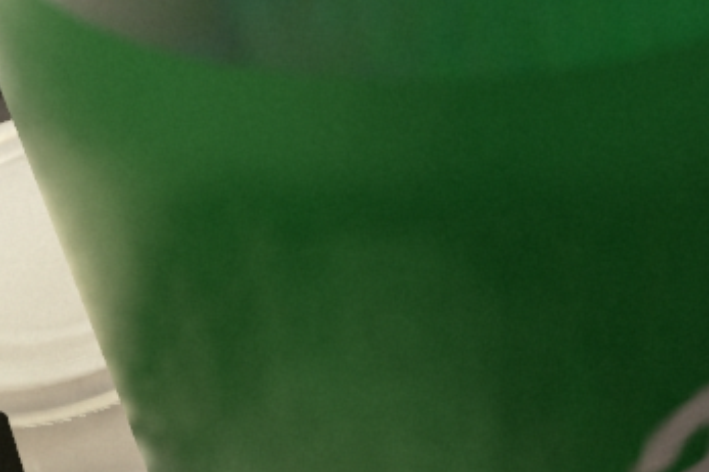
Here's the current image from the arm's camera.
### The gripper needs to line up with point 70,385; what side-to-side move does that take? (Unit: inches) Round it.
4 inches left

### How far past the fingertips, in the pointing direction, is point 39,346? (Unit: inches) Round it.
5 inches

### Please report the left/right offset of point 39,346 from the gripper. (Unit: inches) Round it.
4 inches left

### Estimate how much forward motion is left before the fingertips come level with point 70,385. (Unit: inches) Round it.
5 inches

